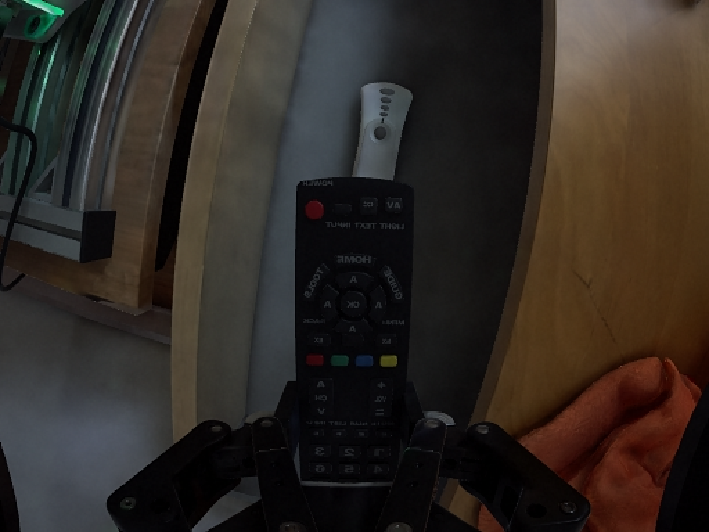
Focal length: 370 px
* **the white remote control at <378, 132> rearward offset from the black remote control at <341, 446>:** 22.9 cm
* **the point at <708, 114> depth:** 18.7 cm
* **distance camera to the point at <133, 180>:** 24.2 cm
* **range the black remote control at <341, 446> to the point at <406, 142>:** 35.9 cm
* **the point at <406, 142>-the point at <94, 173> closer to camera:** the point at <94, 173>
* **distance camera to the point at <47, 176>:** 21.0 cm
